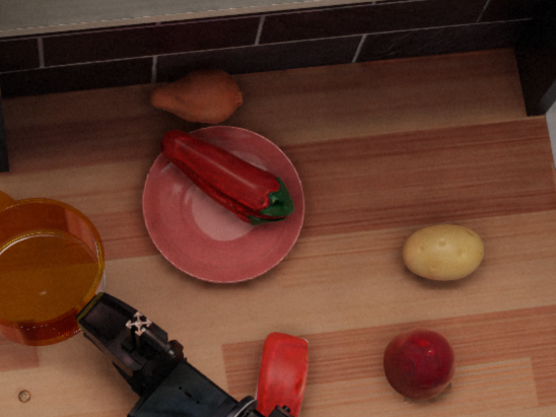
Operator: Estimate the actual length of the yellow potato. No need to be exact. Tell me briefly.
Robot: 2 inches end to end.
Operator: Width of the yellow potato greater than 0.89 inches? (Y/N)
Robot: Y
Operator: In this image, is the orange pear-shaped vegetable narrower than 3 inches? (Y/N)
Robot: Y
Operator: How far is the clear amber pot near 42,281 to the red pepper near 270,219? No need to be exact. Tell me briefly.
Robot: Best guess: 5 inches.
